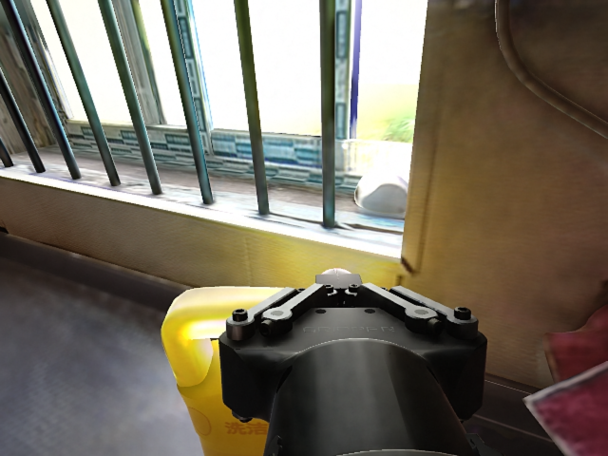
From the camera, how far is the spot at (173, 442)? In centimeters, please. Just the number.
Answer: 38.3
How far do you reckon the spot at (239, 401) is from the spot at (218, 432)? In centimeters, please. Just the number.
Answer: 19.4
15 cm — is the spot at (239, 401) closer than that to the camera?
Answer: yes
